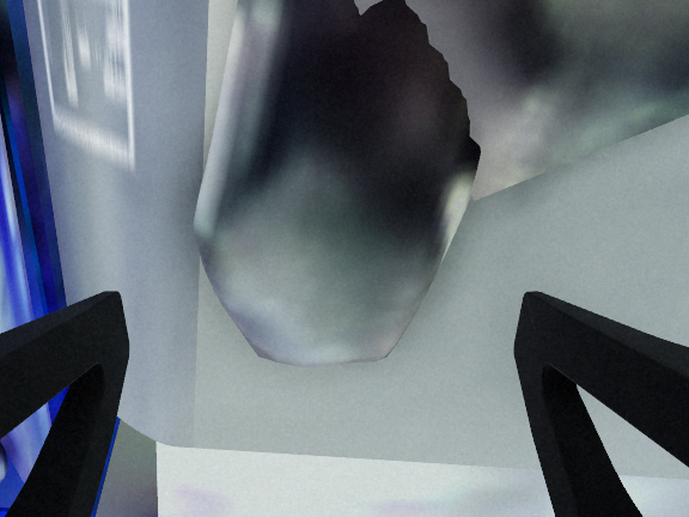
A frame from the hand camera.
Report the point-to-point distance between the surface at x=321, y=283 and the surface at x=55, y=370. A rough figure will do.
Roughly 5 centimeters.
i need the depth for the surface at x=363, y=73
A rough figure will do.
Roughly 10 centimeters.
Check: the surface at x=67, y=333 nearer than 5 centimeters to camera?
No.
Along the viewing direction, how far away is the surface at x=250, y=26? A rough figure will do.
Roughly 10 centimeters.
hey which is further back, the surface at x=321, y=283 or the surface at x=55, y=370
The surface at x=321, y=283.
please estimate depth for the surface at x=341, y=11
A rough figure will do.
Roughly 10 centimeters.
